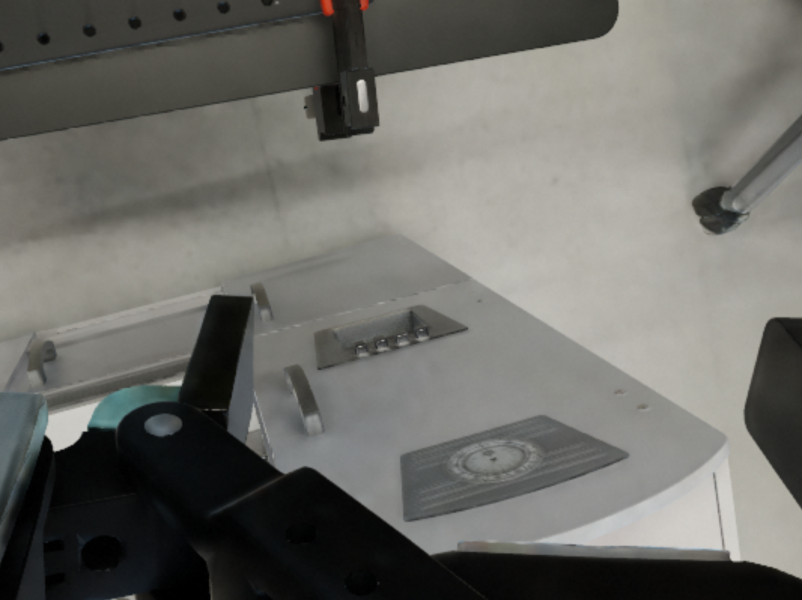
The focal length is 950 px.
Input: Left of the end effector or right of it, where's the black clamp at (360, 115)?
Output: left
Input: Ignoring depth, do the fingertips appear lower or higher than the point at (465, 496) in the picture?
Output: higher
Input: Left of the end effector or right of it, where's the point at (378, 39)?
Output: left
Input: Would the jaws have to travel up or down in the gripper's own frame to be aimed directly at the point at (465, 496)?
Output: down
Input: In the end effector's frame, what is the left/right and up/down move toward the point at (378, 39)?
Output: 1.1 cm left / 3.7 cm down
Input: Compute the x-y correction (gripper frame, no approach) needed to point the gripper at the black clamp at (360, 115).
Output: 2.2 cm left / 6.7 cm down
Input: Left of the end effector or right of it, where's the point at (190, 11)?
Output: left
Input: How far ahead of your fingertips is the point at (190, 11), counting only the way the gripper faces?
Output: 40.1 cm
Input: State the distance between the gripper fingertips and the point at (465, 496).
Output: 38.3 cm
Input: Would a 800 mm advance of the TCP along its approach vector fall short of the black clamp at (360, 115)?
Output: no
